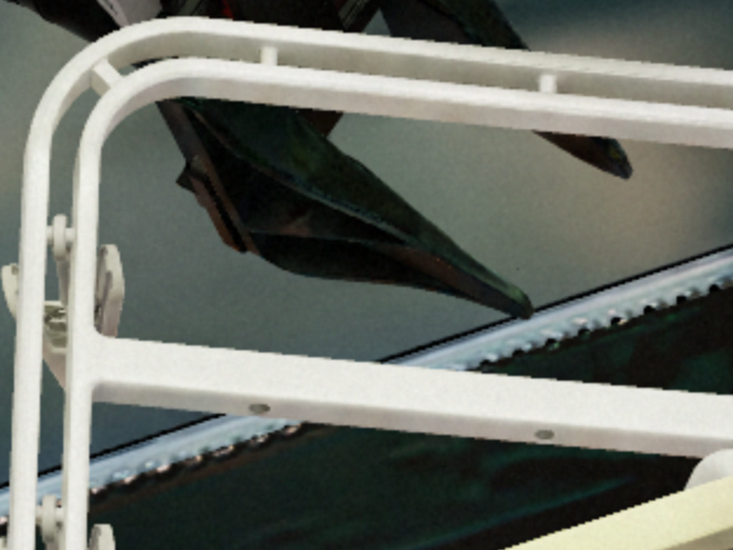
Would you say the white hanger at [212, 379] sits under 3.5 meters away from the camera?
yes

is pixel [156, 255] further away than 4 meters from cam
no

At what distance from the camera does pixel [698, 450] appear in metres? A rough figure will do.
1.7 meters

Pixel [285, 320] — depth in metres? A rough figure will do.
2.3 meters

What is the distance between the camera and pixel [15, 217] in metres? A rough figure will do.
2.3 meters

Pixel [388, 106]: more than 1.1 meters from the lens or not?
yes

Distance of pixel [254, 534] from the lens in metres? A rough figure will do.
2.2 meters

